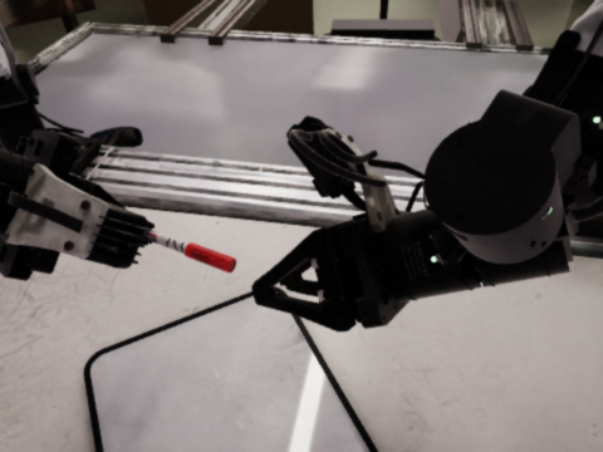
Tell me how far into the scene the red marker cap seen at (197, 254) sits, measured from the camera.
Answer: 38.9 centimeters
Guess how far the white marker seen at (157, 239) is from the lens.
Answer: 40.6 centimeters
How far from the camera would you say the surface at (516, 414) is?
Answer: 42.8 centimeters
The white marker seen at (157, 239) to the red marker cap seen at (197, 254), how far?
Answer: 4.2 centimeters
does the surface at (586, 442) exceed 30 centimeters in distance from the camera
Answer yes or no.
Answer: yes
